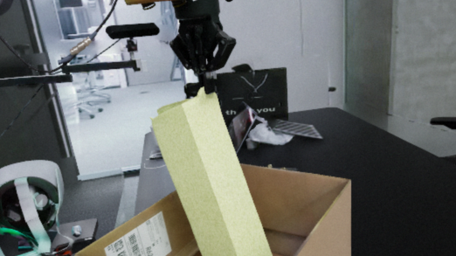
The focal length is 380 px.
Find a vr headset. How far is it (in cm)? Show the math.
Location: (23, 210)
Edges: (21, 162), (35, 250)
Apparent size = √((35 - 21)² + (250 - 162)²) = 89 px
Physical size ≈ 24.5 cm
Depth = focal length × physical size / apparent size = 380 × 24.5 / 89 = 104.6 cm
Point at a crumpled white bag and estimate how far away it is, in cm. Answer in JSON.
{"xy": [262, 129], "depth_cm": 184.1}
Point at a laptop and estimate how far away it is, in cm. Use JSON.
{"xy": [238, 135], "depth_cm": 181.2}
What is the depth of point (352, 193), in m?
1.332
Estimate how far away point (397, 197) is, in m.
1.277
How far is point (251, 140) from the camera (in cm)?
183.1
